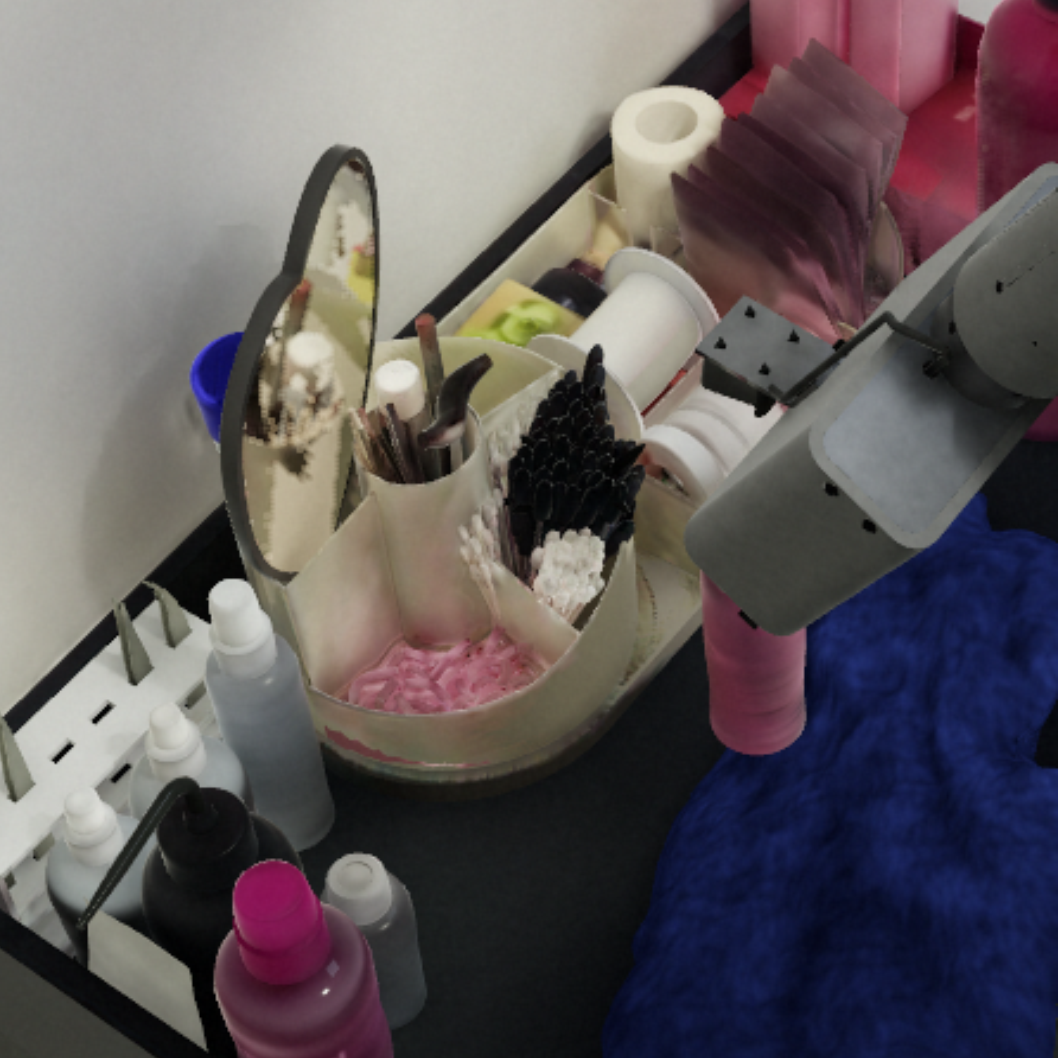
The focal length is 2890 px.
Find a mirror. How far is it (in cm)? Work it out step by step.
Pixel: (276, 480)
Edges: (260, 573), (346, 145)
Apparent size = √((346 − 260)² + (573 − 145)²) = 437 px
True size ≈ 15.9 cm
Distance = focal length × true size ÷ apparent size = 2890 × 15.9 ÷ 437 = 105.2 cm
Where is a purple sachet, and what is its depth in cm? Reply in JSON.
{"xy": [793, 129], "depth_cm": 119.0}
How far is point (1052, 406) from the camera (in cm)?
119.1
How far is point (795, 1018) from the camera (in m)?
1.016
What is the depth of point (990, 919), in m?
1.036
